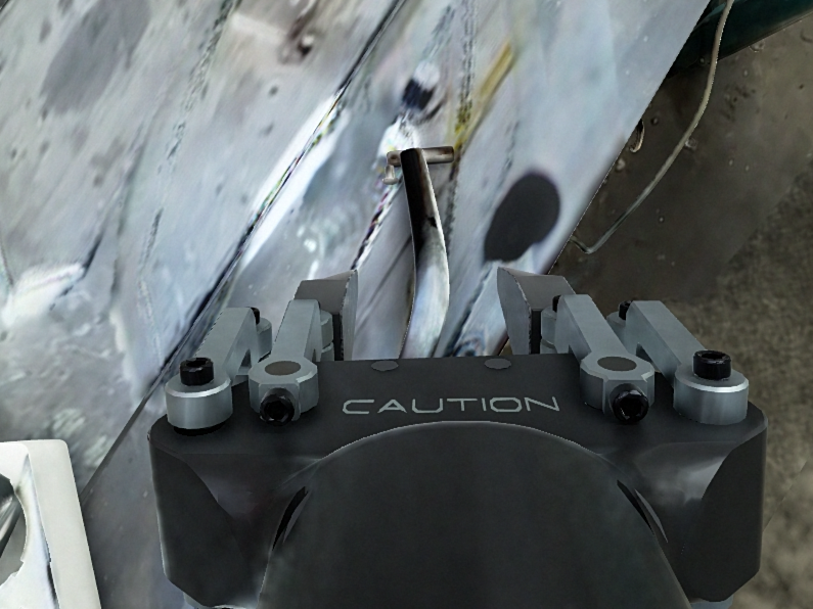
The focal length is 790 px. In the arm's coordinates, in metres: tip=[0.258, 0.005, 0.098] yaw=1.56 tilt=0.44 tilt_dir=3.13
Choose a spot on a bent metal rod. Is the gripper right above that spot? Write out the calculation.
Bent metal rod: at (422, 222)
Where the gripper would land: (425, 287)
Gap right in the picture ≈ 0.000 m
Gap up in the picture ≈ 0.023 m
Picture right, in the arm's axes = (cos(yaw), sin(yaw)) = (cos(1.56), sin(1.56)) = (0.011, 1.000)
Picture up, in the arm's axes = (-sin(yaw), cos(yaw)) = (-1.000, 0.011)
Move = gap right · picture right + gap up · picture up = 0.000 · (0.011, 1.000) + 0.023 · (-1.000, 0.011) = (-0.023, 0.000) m
Goal = tip + move = (0.258, 0.005) + (-0.023, 0.000) = (0.235, 0.005) m
Distance to move = √((-0.023)² + 0.000²) = 0.023 m
Lined up (within 0.02 m)? 0.023 ≥ 0.02, so no
